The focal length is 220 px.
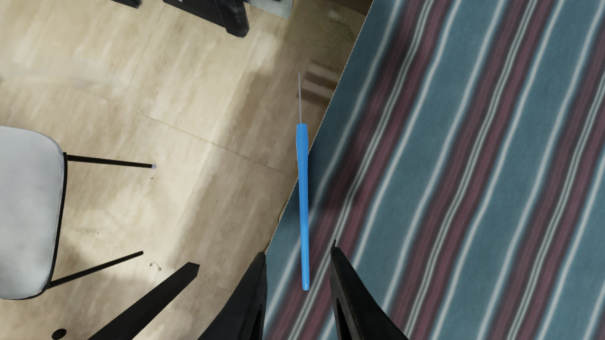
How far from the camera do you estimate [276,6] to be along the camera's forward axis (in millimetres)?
959

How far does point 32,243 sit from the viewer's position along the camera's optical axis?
0.569m

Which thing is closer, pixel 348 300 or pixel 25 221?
pixel 348 300

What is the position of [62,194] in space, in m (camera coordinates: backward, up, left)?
(-0.590, -0.066, 0.649)

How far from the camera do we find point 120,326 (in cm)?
53.7

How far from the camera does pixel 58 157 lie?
1.919 ft

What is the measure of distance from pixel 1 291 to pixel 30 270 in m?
0.088

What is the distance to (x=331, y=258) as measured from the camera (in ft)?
0.300

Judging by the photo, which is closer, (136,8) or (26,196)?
(26,196)

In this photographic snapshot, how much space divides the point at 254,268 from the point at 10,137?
35.86 inches

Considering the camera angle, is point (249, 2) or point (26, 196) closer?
point (26, 196)

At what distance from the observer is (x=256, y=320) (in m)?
0.084

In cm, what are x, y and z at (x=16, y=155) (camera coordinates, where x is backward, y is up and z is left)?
(-57.5, 3.8, 75.5)

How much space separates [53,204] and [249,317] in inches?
32.51

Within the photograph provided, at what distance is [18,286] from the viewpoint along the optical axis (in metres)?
0.565

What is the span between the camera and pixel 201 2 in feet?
2.875

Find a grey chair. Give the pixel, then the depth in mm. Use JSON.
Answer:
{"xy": [35, 226], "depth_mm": 571}

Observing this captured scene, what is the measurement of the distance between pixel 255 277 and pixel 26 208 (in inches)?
33.95
